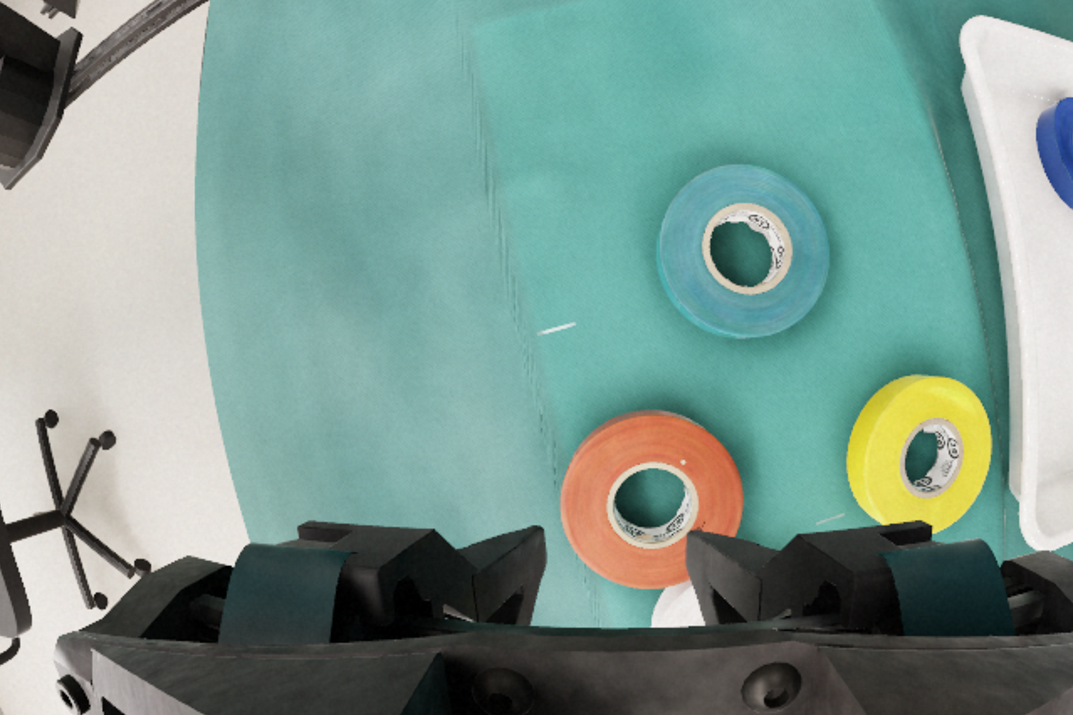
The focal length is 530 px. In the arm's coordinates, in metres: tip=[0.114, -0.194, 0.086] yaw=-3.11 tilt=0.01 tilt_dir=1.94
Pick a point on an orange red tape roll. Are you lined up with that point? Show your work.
Orange red tape roll: at (596, 547)
Going straight down, the gripper lands at: (614, 491)
Error right in the picture ~ -0.008 m
Error up in the picture ~ -0.024 m
Picture right, in the arm's axes = (cos(yaw), sin(yaw)) = (cos(-3.11), sin(-3.11)) = (-1.000, -0.032)
Picture up, in the arm's axes = (-sin(yaw), cos(yaw)) = (0.032, -1.000)
Move = error right * picture right + error up * picture up = -0.008 * (-1.000, -0.032) + (-0.024) * (0.032, -1.000) = (0.007, 0.024) m
Goal = tip + move = (0.114, -0.194) + (0.007, 0.024) = (0.121, -0.170) m
Length of the move = sqrt(0.007**2 + 0.024**2) = 0.025 m
Lined up (within 0.02 m)? 0.025 >= 0.02, so no
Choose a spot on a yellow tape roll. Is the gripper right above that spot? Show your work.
Yellow tape roll: at (964, 432)
Going straight down, the gripper lands at: (614, 491)
Error right in the picture ~ 0.164 m
Error up in the picture ~ 0.019 m
Picture right, in the arm's axes = (cos(yaw), sin(yaw)) = (cos(-3.11), sin(-3.11)) = (-1.000, -0.032)
Picture up, in the arm's axes = (-sin(yaw), cos(yaw)) = (0.032, -1.000)
Move = error right * picture right + error up * picture up = 0.164 * (-1.000, -0.032) + 0.019 * (0.032, -1.000) = (-0.163, -0.024) m
Goal = tip + move = (0.114, -0.194) + (-0.163, -0.024) = (-0.049, -0.218) m
Length of the move = sqrt((-0.163)**2 + (-0.024)**2) = 0.165 m
Lined up (within 0.02 m)? 0.165 >= 0.02, so no
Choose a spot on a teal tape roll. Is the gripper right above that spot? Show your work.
Teal tape roll: at (800, 230)
Going straight down, the gripper lands at: (614, 491)
Error right in the picture ~ 0.076 m
Error up in the picture ~ 0.107 m
Picture right, in the arm's axes = (cos(yaw), sin(yaw)) = (cos(-3.11), sin(-3.11)) = (-1.000, -0.032)
Picture up, in the arm's axes = (-sin(yaw), cos(yaw)) = (0.032, -1.000)
Move = error right * picture right + error up * picture up = 0.076 * (-1.000, -0.032) + 0.107 * (0.032, -1.000) = (-0.073, -0.109) m
Goal = tip + move = (0.114, -0.194) + (-0.073, -0.109) = (0.041, -0.303) m
Length of the move = sqrt((-0.073)**2 + (-0.109)**2) = 0.131 m
Lined up (within 0.02 m)? 0.131 >= 0.02, so no
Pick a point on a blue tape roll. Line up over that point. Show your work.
Blue tape roll: at (1070, 172)
Going straight down, the gripper lands at: (614, 491)
Error right in the picture ~ 0.272 m
Error up in the picture ~ 0.164 m
Picture right, in the arm's axes = (cos(yaw), sin(yaw)) = (cos(-3.11), sin(-3.11)) = (-1.000, -0.032)
Picture up, in the arm's axes = (-sin(yaw), cos(yaw)) = (0.032, -1.000)
Move = error right * picture right + error up * picture up = 0.272 * (-1.000, -0.032) + 0.164 * (0.032, -1.000) = (-0.267, -0.173) m
Goal = tip + move = (0.114, -0.194) + (-0.267, -0.173) = (-0.153, -0.367) m
Length of the move = sqrt((-0.267)**2 + (-0.173)**2) = 0.318 m
Lined up to begin with (within 0.02 m)? 0.318 >= 0.02, so no
